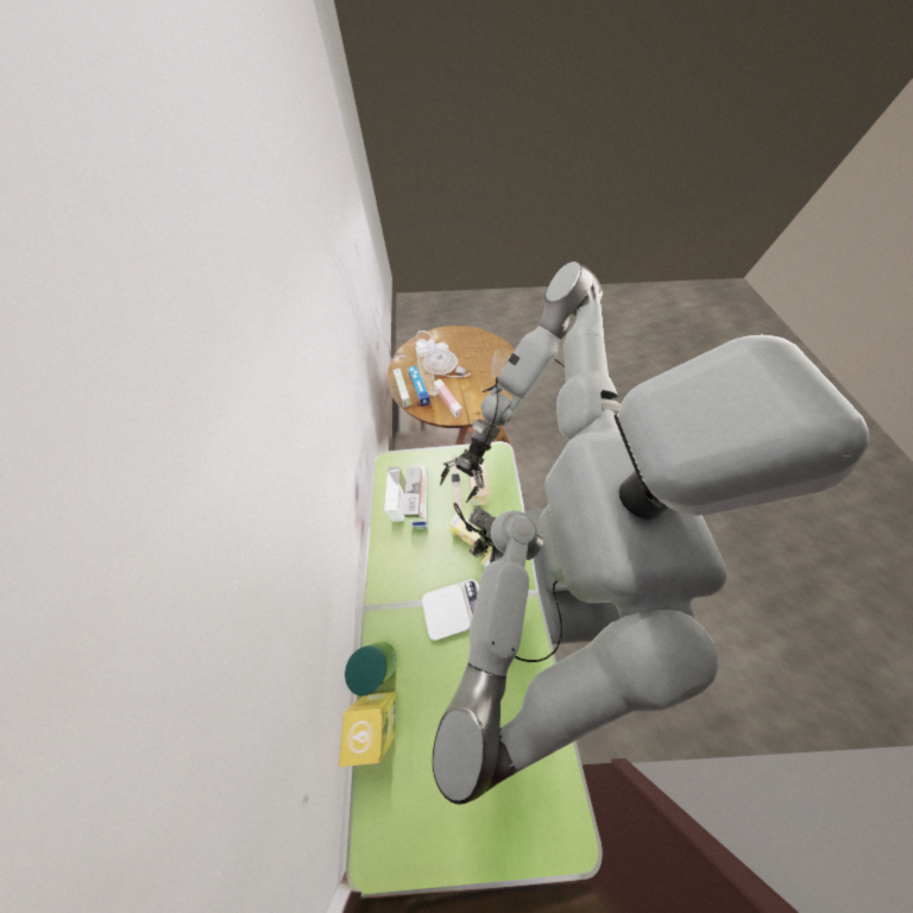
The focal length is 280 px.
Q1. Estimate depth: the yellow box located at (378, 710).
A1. 27.2 inches, roughly.

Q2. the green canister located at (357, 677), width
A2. About 4.3 inches.

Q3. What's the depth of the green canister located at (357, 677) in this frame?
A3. Looks like 28.7 inches.

